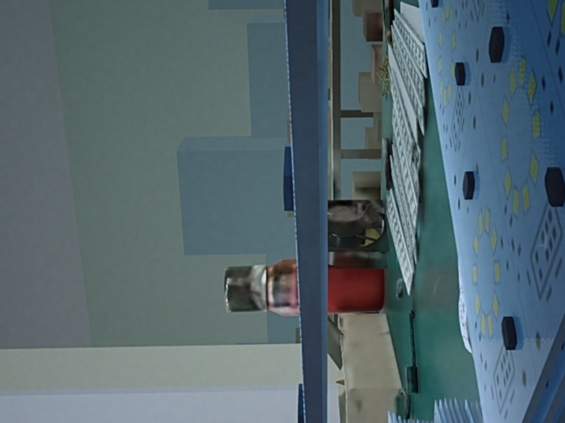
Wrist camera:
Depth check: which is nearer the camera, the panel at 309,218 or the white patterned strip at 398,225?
the panel
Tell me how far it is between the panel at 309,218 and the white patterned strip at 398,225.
1.006 m
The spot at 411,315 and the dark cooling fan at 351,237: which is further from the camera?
the dark cooling fan at 351,237
